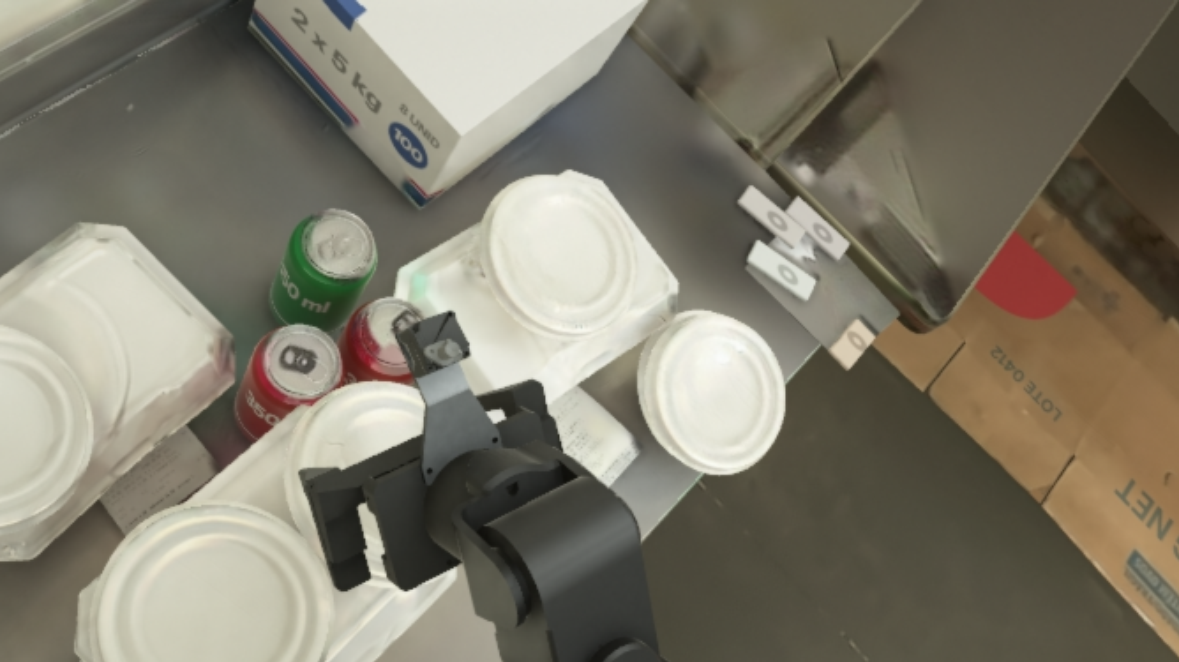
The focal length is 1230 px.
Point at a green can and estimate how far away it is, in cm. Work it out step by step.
Position in the image: (339, 239)
Endpoints: (282, 256), (365, 288)
Span in pixels = sqrt((365 - 282)**2 + (288 - 256)**2) = 89 px
Actual span ~ 6.6 cm
Distance = focal length * actual span / span in pixels = 1230 * 6.6 / 89 = 91.2 cm
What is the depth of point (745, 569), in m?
2.002
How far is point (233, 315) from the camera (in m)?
0.976
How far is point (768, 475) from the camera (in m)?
2.076
